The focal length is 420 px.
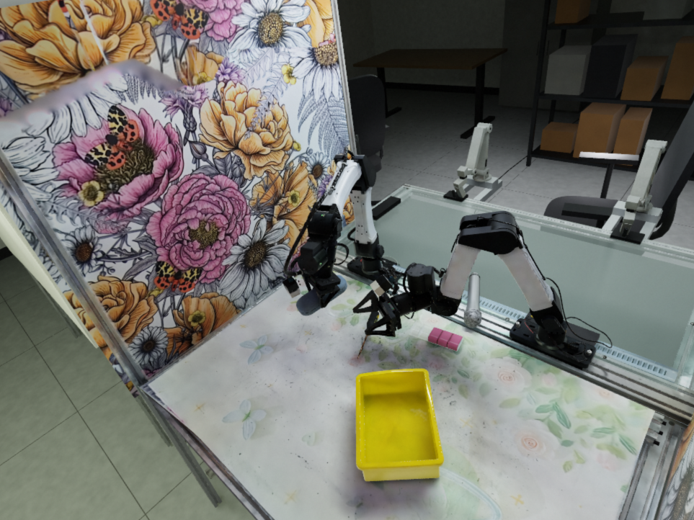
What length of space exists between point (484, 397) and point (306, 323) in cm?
57.4

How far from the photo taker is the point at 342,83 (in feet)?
5.052

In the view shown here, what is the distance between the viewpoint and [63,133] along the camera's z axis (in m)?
0.944

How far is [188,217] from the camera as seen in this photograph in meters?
1.238

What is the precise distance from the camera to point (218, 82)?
1.189 m

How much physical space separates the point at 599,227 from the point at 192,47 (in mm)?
1696

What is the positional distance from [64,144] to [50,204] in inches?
5.61

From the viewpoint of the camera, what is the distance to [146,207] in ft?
3.723

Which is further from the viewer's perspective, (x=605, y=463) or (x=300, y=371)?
(x=300, y=371)

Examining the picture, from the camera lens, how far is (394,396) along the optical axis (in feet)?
3.499

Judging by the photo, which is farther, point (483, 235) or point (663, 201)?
point (663, 201)

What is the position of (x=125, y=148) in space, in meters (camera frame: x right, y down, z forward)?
(-0.563, -0.282, 1.050)

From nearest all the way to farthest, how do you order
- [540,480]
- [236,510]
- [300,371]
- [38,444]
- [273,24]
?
[540,480], [300,371], [273,24], [236,510], [38,444]

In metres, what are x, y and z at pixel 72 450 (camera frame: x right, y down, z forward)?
(-1.314, 0.912, 1.980)

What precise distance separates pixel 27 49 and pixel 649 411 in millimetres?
1553

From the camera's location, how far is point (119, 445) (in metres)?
1.968

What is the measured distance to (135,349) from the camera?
123.8 cm

